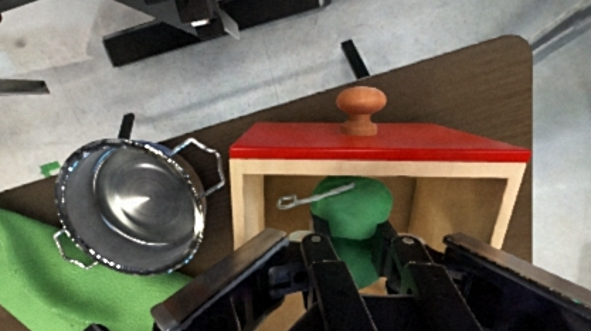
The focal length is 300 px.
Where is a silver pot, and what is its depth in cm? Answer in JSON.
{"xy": [155, 188], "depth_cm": 22.3}
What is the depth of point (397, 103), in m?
0.194
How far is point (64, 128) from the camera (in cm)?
93.8
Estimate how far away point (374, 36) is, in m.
0.804
